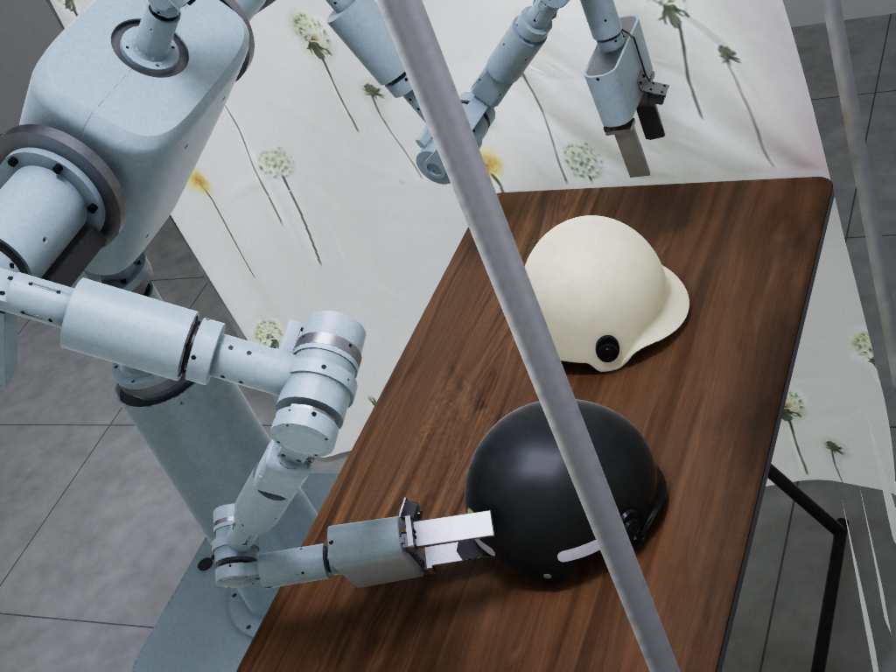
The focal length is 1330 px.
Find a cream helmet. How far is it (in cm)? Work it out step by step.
Pixel: (628, 305)
Endpoints: (557, 224), (640, 349)
Span in pixels = √((640 − 557)² + (349 − 224)²) = 150 px
Real span ≈ 20.6 cm
Depth = focal length × real span ÷ span in pixels = 1330 × 20.6 ÷ 150 = 182.7 cm
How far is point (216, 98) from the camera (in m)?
1.58
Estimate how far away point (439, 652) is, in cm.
155.6
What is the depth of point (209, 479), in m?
2.01
